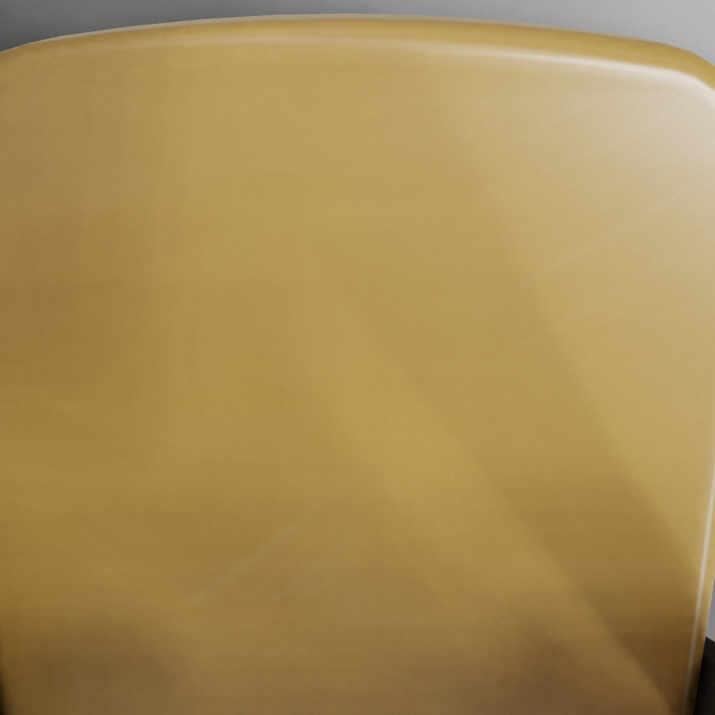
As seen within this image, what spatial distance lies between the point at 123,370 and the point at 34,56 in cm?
2.8

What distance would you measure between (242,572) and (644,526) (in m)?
0.040

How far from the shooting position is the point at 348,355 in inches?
3.23

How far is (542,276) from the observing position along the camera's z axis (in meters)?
0.080

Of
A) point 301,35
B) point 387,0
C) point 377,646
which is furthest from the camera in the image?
point 387,0

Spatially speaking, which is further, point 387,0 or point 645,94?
point 387,0

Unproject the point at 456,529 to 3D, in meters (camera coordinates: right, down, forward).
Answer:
(0.010, 0.017, 0.089)

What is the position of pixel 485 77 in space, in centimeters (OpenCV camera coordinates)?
(1.0, -2.3, 7.3)

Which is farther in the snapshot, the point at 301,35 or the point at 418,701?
the point at 418,701

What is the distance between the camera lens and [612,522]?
0.292 ft

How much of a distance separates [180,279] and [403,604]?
4.0 centimetres

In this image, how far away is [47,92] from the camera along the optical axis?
73mm

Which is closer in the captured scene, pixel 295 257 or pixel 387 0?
pixel 295 257

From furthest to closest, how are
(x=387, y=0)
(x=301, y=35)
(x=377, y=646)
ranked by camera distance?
(x=387, y=0), (x=377, y=646), (x=301, y=35)

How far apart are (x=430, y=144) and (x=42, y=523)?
0.052 metres

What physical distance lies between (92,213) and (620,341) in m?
0.048

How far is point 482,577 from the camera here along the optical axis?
0.091m

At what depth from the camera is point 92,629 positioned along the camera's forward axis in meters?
0.093

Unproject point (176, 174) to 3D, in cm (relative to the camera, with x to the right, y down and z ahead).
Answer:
(-1.5, -1.5, 7.6)

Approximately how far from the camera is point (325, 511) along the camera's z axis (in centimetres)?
8.8

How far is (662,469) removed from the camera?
0.087m

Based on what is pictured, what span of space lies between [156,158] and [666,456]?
54mm

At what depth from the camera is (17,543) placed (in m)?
0.089
